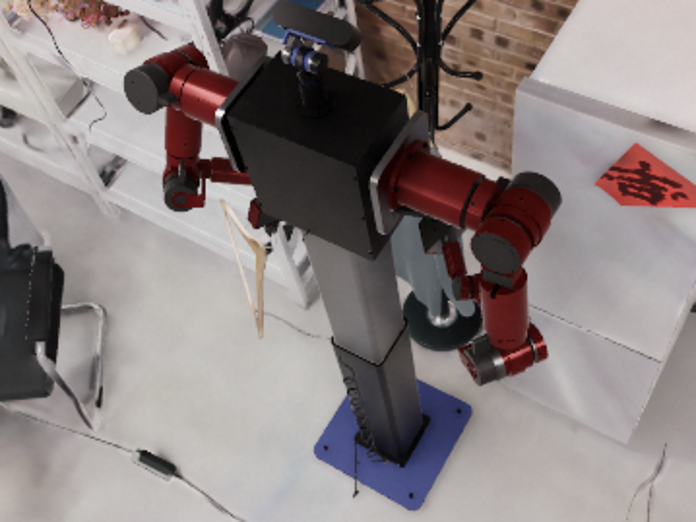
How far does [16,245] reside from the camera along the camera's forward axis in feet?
9.63

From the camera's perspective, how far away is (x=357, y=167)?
1.51m

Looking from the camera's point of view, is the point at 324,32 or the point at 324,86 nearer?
the point at 324,32

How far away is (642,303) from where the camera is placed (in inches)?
83.88

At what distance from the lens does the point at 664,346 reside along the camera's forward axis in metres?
2.23

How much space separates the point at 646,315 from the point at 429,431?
1043 millimetres

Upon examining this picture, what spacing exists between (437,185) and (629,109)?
18.78 inches

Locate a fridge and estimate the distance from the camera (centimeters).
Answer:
[609, 266], 208.0 centimeters

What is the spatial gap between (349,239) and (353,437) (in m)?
1.42

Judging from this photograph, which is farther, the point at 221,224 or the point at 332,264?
the point at 221,224

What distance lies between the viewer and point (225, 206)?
101.85 inches

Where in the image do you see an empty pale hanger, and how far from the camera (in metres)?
[225, 206], 2.587 metres

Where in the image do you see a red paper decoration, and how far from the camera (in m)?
(632, 171), 1.757 m

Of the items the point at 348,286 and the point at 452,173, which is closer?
the point at 452,173

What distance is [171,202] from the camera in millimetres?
2017

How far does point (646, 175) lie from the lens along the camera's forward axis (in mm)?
1747

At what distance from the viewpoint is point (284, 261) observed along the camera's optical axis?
3034mm

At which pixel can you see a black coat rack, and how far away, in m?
(429, 35), 1.953 m

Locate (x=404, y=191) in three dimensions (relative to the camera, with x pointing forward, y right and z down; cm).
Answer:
(157.0, 10.2, -12.6)

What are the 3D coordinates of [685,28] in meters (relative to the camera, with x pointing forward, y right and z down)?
(1.828, 0.705, -0.487)

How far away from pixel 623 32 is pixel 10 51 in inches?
79.14
